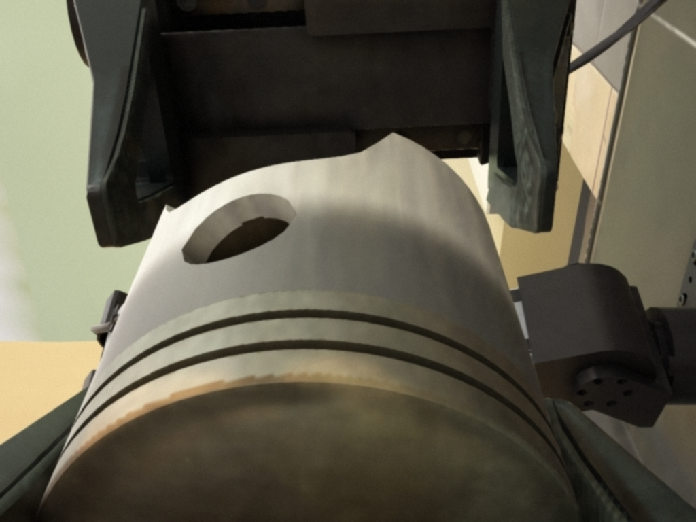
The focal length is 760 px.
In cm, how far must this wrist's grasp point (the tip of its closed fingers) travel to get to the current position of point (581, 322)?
36.9

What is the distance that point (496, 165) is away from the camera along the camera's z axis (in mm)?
206

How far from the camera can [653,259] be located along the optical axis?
2.155 feet

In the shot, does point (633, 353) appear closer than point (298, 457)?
No

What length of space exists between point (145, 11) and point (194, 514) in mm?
146

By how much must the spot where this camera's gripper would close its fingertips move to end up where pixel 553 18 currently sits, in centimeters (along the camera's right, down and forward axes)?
(5.1, -7.9, 7.4)

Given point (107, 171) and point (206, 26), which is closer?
point (107, 171)

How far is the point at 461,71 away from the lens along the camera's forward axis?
0.218 meters

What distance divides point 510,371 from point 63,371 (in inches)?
34.38

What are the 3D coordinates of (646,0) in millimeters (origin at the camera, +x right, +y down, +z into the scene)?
(267, -233, 679)

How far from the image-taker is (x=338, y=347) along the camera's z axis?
67 mm

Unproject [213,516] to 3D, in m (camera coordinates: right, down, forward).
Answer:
(-0.012, 0.023, 0.068)

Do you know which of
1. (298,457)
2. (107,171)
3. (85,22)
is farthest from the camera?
(85,22)

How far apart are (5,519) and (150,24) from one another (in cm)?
15.3

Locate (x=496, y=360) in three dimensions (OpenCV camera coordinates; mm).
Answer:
(15, 10, 75)

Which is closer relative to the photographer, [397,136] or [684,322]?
[397,136]

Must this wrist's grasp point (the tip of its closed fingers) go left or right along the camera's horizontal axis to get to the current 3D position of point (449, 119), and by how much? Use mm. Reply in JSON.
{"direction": "right", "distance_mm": 33}

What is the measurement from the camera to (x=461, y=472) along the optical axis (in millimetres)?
67

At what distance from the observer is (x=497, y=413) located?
6.7cm

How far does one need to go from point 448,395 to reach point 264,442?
0.016 metres

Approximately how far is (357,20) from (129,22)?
0.061 m

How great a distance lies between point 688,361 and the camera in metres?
0.454

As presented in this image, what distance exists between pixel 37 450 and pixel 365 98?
163 mm

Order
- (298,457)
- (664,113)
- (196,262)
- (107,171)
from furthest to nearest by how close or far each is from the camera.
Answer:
1. (664,113)
2. (107,171)
3. (196,262)
4. (298,457)

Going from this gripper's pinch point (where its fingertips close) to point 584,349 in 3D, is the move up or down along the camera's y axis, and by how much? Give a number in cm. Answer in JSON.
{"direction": "down", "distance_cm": 2.7}

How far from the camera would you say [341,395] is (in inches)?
2.48

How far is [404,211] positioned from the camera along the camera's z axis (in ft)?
0.298
